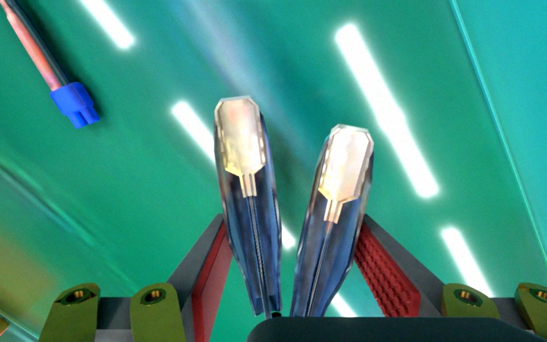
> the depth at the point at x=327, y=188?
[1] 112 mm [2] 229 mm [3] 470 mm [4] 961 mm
[1]
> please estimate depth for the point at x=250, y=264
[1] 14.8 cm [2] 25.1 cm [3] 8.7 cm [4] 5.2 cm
[1]
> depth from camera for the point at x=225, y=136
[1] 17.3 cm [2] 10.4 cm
[2]
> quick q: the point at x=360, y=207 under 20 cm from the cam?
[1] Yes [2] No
[1]
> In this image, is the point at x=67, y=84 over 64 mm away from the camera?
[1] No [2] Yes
[2]
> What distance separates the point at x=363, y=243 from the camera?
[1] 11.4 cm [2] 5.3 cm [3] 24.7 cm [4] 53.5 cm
[1]
